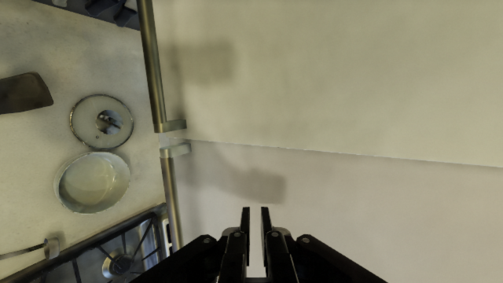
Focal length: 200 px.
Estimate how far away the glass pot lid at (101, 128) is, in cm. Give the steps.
Real size ~ 16.9 cm
Edge pixels: (101, 94), (101, 149)
Apparent size = 149 - 94 = 55 px
Depth = focal length * real size / apparent size = 200 * 16.9 / 55 = 61.5 cm
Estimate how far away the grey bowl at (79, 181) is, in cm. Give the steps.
Real size ~ 17.9 cm
Edge pixels: (91, 152), (91, 214)
Apparent size = 214 - 152 = 62 px
Depth = focal length * real size / apparent size = 200 * 17.9 / 62 = 57.7 cm
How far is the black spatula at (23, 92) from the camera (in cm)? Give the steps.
Real size ~ 8.0 cm
Edge pixels: (19, 74), (27, 110)
Apparent size = sqrt((27 - 19)**2 + (110 - 74)**2) = 37 px
Depth = focal length * real size / apparent size = 200 * 8.0 / 37 = 43.2 cm
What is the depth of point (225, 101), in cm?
20.5
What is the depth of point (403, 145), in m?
0.133
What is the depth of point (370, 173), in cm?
15.0
